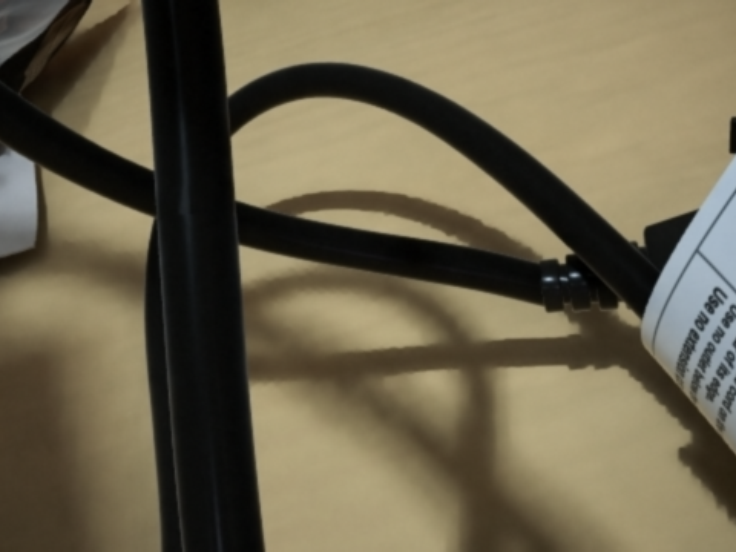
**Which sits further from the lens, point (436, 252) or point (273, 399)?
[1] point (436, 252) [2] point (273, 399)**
2

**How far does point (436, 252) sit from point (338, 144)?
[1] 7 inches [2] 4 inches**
2

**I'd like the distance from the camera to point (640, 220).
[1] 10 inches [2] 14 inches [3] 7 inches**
1

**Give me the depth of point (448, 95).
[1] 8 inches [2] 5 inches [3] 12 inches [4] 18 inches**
3

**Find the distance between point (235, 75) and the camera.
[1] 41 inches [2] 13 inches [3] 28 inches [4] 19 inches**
2

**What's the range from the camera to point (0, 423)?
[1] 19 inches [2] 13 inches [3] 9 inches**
3

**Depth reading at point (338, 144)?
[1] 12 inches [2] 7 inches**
1

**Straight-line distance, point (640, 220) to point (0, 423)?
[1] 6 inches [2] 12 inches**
1

